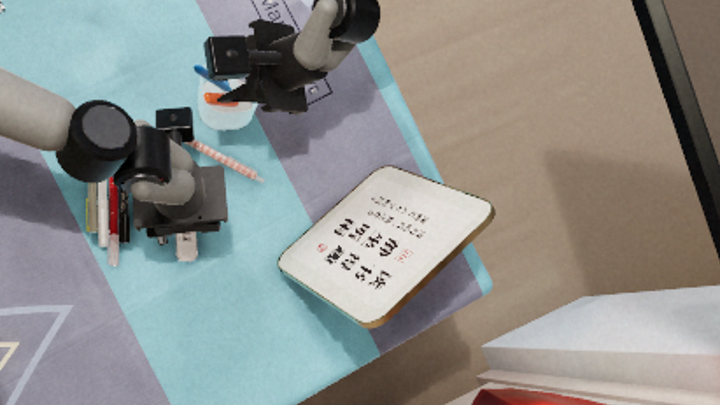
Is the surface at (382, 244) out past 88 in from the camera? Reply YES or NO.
NO.
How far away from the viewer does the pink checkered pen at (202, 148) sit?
46.0 in.
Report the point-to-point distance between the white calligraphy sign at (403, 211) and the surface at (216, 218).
8.8 in.
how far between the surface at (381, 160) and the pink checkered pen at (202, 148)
9.1 in.
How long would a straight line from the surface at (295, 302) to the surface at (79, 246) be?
10.7 in.
